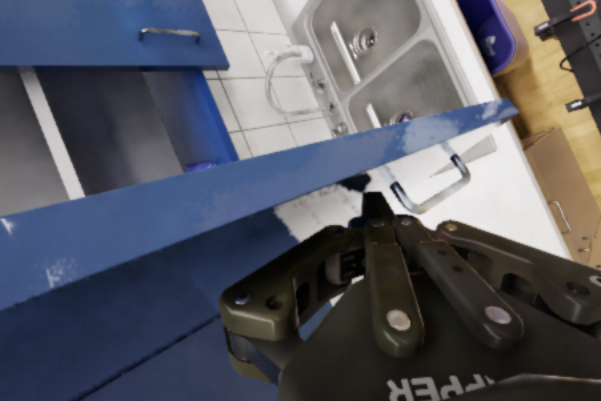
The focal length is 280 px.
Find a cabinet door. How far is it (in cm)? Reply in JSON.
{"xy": [557, 159], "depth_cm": 110.0}
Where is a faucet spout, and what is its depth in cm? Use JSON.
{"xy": [295, 53], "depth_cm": 96.2}
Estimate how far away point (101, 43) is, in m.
0.478
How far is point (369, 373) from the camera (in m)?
0.064
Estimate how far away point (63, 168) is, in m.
0.442
